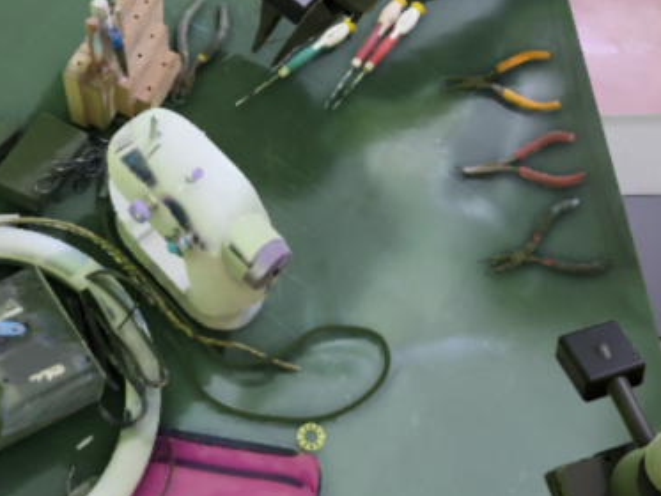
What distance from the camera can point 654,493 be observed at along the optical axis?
726mm

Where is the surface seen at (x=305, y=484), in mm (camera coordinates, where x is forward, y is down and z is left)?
(976, 187, 20)

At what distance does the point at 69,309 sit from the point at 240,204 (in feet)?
0.626

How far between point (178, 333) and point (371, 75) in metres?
0.306

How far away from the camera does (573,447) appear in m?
1.027

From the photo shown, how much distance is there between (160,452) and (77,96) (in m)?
0.310

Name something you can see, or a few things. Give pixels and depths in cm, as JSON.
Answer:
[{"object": "cutting pliers", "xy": [185, 80], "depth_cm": 111.1}, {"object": "white mini sewing machine", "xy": [206, 227], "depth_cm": 89.9}, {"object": "dark power adapter", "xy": [45, 147], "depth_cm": 104.6}]

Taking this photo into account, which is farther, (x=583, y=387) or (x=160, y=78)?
(x=160, y=78)

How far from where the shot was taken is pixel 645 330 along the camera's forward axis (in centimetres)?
107.2

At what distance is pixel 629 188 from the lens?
1.651m

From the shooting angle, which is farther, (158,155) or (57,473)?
(57,473)

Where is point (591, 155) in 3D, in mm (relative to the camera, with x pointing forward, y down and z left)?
(1130, -85, -236)

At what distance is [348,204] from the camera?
1088mm

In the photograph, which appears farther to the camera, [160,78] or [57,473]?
[160,78]

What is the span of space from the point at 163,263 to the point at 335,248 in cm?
15.8

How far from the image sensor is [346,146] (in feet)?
3.639

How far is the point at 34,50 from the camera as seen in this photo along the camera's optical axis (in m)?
1.115

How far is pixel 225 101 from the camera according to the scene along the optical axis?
111.4 centimetres
